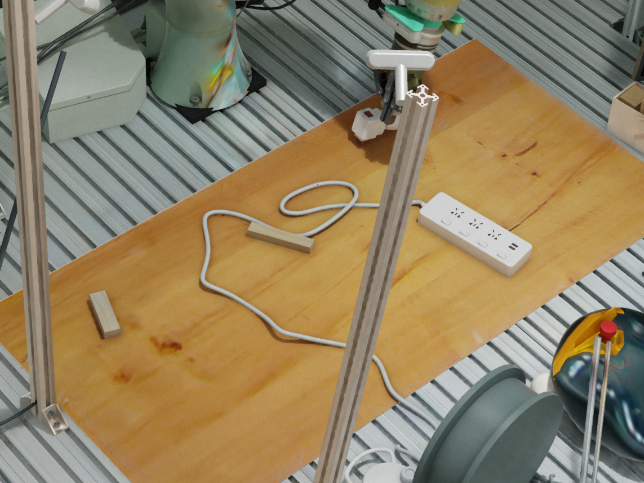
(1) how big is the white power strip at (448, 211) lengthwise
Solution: around 0.22 meters
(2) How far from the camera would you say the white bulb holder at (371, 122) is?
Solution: around 3.34 meters
